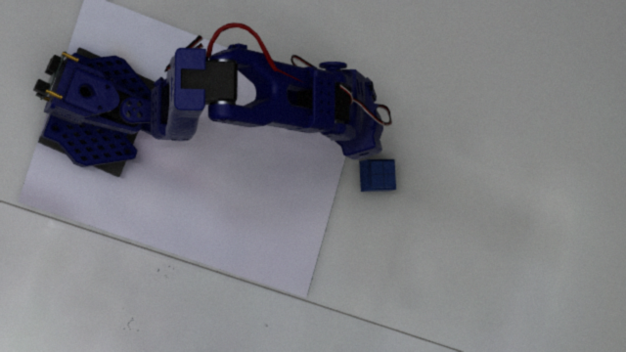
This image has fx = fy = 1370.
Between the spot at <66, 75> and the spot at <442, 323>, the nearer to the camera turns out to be the spot at <66, 75>.
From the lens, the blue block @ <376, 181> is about 1.37 metres away.
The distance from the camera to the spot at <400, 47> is 1.42 metres.
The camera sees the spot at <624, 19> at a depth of 1.52 metres.
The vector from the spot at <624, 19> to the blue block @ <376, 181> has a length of 0.37 metres.
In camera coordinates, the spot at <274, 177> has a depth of 1.35 metres.
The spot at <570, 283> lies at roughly 1.46 metres from the camera.
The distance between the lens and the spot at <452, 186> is 1.42 metres.
